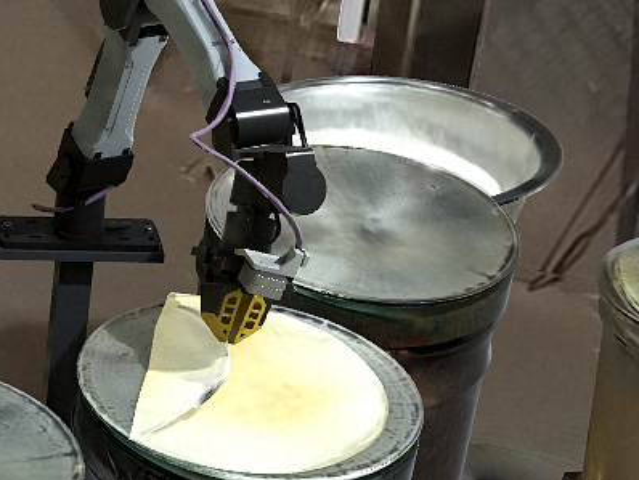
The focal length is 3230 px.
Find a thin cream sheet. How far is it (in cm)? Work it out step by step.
Pixel: (317, 403)
Edge pixels: (149, 368), (386, 421)
Span in the image = sqrt((386 - 149)**2 + (421 - 368)**2) = 243 px
Physical span ~ 26.8 cm
Depth = focal length * physical span / span in the image = 3230 * 26.8 / 243 = 356.2 cm
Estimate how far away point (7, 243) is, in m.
3.95
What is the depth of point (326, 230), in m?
3.90
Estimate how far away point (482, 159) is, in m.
4.57
